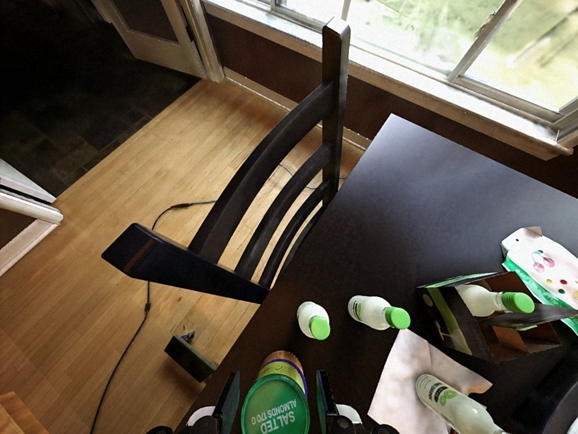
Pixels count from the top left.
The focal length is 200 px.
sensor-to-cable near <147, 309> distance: 1.065 meters
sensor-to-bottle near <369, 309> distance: 0.309 meters
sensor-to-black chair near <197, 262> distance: 0.211 meters
